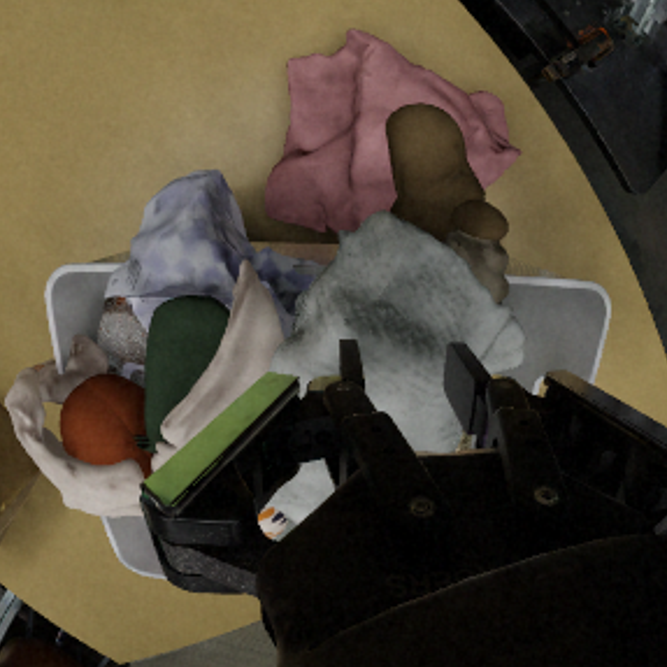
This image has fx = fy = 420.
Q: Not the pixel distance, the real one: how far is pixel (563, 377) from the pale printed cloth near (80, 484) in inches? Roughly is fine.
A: 10
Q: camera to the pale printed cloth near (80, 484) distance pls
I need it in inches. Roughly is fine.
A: 8
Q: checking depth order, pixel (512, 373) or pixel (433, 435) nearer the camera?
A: pixel (433, 435)
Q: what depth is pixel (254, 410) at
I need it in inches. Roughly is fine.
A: 4
